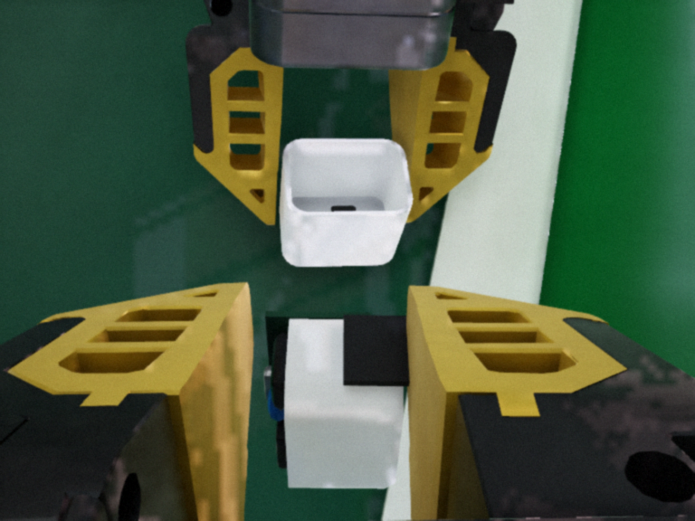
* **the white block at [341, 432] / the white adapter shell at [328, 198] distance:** 14.2 centimetres
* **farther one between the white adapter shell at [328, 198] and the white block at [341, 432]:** The white adapter shell
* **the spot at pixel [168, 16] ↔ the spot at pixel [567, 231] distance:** 18.7 centimetres
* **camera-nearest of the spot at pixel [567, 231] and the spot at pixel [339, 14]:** The spot at pixel [339, 14]
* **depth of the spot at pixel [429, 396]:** 9.0 centimetres
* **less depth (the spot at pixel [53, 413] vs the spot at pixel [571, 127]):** The spot at pixel [53, 413]
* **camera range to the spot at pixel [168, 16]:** 32.3 centimetres
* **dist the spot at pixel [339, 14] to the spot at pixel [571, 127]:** 20.6 centimetres
